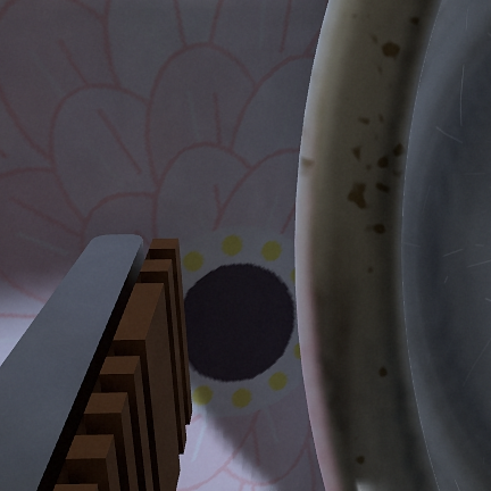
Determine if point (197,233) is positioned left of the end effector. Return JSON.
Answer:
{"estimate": true}
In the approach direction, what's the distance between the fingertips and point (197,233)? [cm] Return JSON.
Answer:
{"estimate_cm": 7.7}
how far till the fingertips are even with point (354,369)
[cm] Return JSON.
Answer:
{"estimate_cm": 1.5}
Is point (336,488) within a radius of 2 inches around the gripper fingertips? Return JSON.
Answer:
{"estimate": true}
